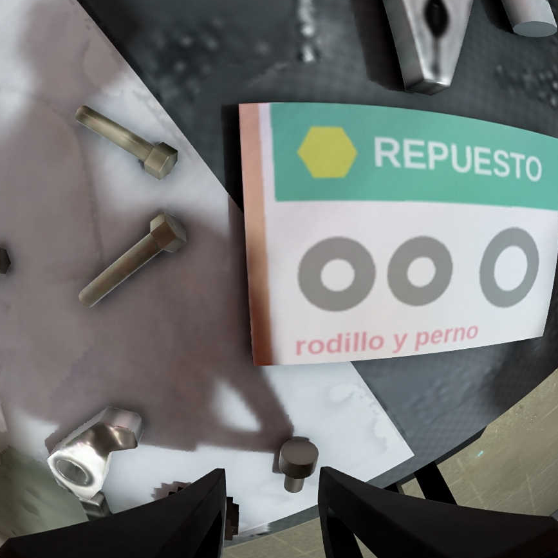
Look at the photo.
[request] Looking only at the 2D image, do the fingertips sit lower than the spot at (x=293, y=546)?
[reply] No.
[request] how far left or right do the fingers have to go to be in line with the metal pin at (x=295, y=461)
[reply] 0.3 inches to the right.
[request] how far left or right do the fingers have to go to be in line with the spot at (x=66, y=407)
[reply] 3.0 inches to the left.
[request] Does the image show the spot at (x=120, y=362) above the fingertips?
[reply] Yes.
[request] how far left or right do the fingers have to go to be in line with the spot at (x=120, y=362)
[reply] 1.9 inches to the left.
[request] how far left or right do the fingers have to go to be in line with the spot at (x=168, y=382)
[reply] 1.3 inches to the left.
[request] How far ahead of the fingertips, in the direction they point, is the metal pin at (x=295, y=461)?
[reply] 0.2 inches.
